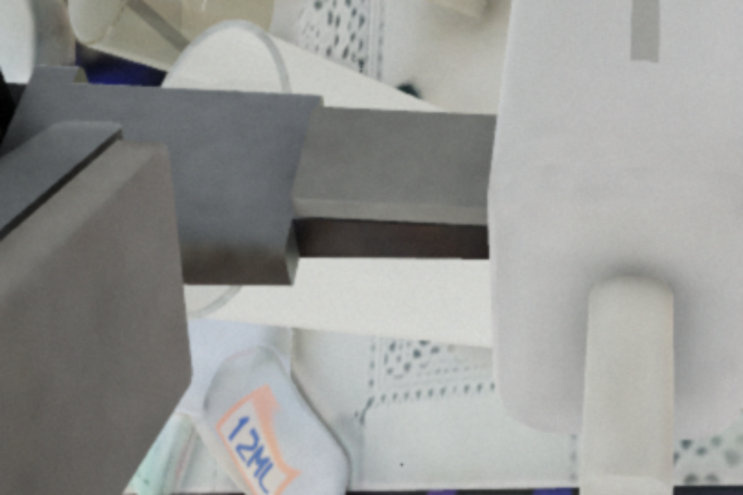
The gripper's remaining advance to be level with the surface at (738, 69) is 37 mm.
Looking at the white bottle seen at (309, 481) and the surface at (188, 133), the one closer to the robot's fingers is the surface at (188, 133).
Seen from the wrist camera, the surface at (738, 69) is offset from the fingertips by 15 mm to the right.
Aligning the fingers with the surface at (738, 69), as seen in the wrist camera, takes a vertical move of 5 mm up.
